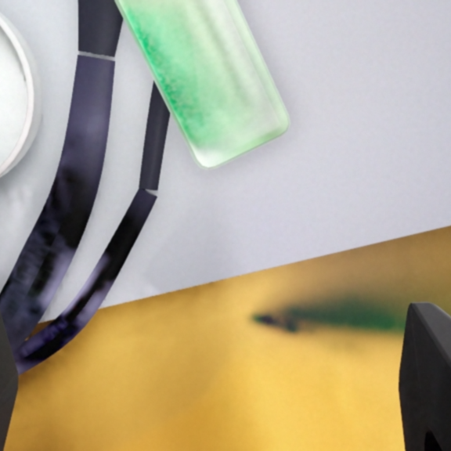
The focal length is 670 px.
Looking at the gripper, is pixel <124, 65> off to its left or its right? left
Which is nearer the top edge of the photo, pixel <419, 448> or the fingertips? the fingertips
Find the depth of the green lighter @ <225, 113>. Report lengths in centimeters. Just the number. 16.5
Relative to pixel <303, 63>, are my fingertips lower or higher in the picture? lower
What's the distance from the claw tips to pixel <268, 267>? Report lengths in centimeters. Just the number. 10.4
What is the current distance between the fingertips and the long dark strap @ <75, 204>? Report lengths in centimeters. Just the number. 10.0
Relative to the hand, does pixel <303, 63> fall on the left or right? right
